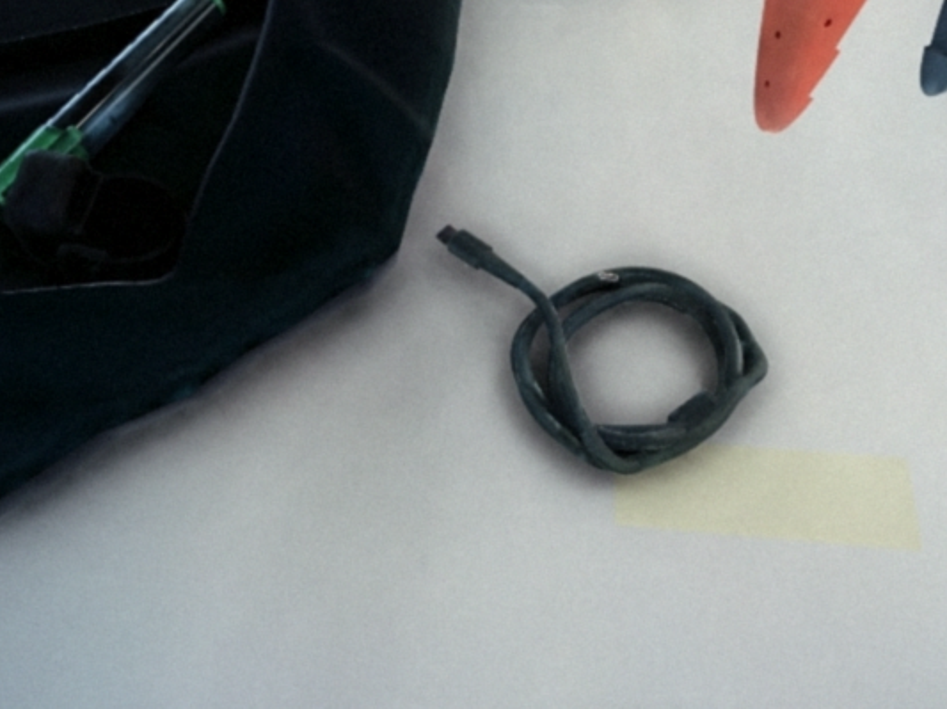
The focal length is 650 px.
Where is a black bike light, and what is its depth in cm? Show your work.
Location: (82, 215)
Edges: (79, 275), (106, 174)
Apparent span = sqrt((106 - 79)**2 + (275 - 174)**2) = 105 px
Actual span ~ 3.3 cm
Depth = focal length * actual span / apparent span = 650 * 3.3 / 105 = 20.4 cm
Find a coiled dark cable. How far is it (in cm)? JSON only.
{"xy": [569, 427], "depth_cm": 19.0}
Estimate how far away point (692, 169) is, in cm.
25.1
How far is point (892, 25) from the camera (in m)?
0.299
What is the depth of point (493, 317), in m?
0.216
